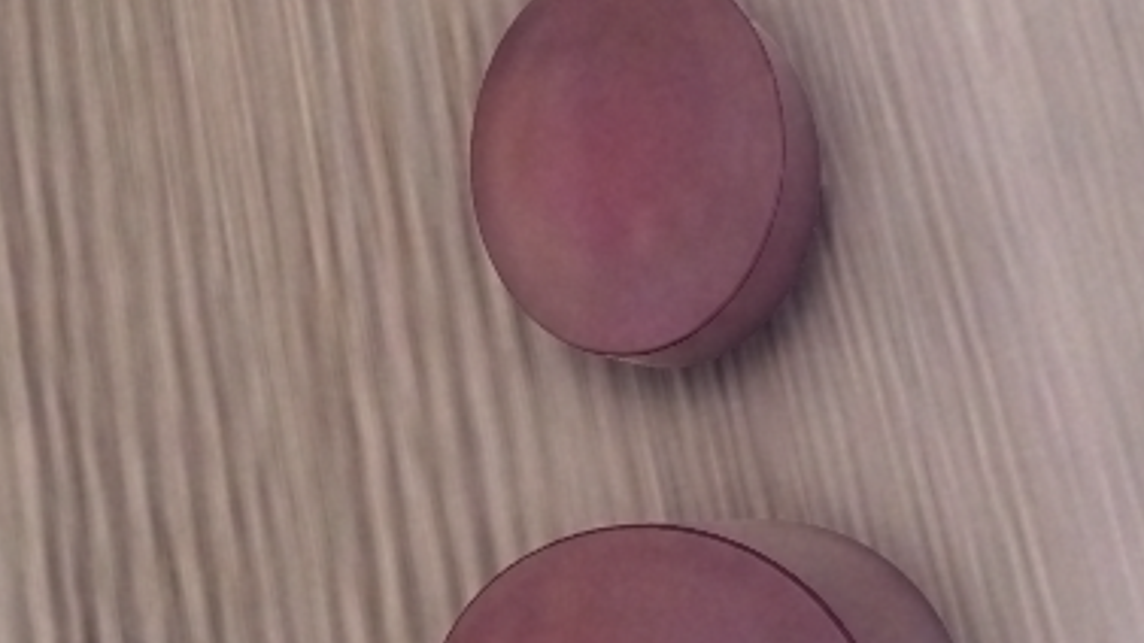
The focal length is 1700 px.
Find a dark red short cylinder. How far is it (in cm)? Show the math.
Position in the image: (666, 241)
Edge pixels: (473, 124), (818, 193)
Size in the image = sqrt((818 - 473)^2 + (193 - 124)^2) = 352 px
Actual size: about 3.6 cm
Depth = focal length * actual size / size in the image = 1700 * 3.6 / 352 = 17.4 cm
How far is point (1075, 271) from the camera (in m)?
0.175
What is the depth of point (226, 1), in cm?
20.5
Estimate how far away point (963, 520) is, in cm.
17.5
